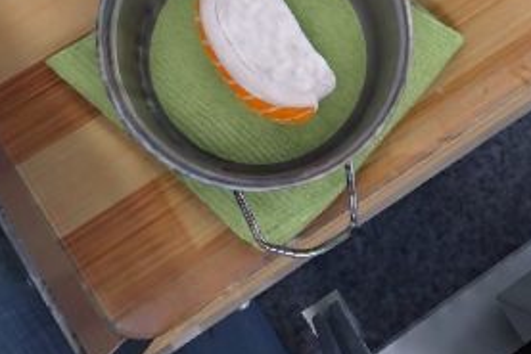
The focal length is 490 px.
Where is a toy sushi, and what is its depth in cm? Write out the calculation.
Location: (250, 37)
Opposite edges: (218, 71), (295, 19)
Size in the image = sqrt((295 - 218)^2 + (71 - 19)^2) = 93 px
True size ≈ 2.9 cm
Distance = focal length * true size / size in the image = 490 * 2.9 / 93 = 15.3 cm
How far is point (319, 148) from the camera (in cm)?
17.6
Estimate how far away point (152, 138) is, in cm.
14.9
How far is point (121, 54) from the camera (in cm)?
15.9
